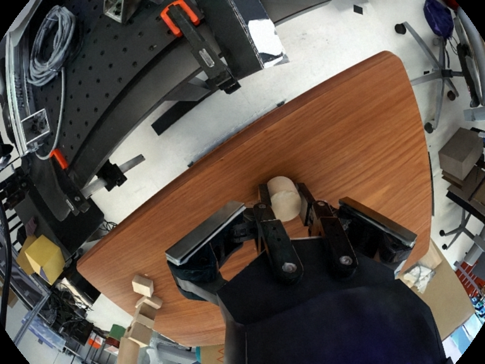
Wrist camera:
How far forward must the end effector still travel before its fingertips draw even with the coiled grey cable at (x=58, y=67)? The axial distance from the jaws to the coiled grey cable at (x=58, y=67) is 29 mm.
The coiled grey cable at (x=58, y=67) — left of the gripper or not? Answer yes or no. Yes.
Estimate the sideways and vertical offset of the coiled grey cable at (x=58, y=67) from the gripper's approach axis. To center the coiled grey cable at (x=58, y=67) on the tool axis, the gripper moves 281 mm left and 162 mm up.
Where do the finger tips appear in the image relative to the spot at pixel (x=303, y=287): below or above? In the image, the finger tips are above the spot at pixel (x=303, y=287).
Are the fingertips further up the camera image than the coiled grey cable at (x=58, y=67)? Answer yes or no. No.
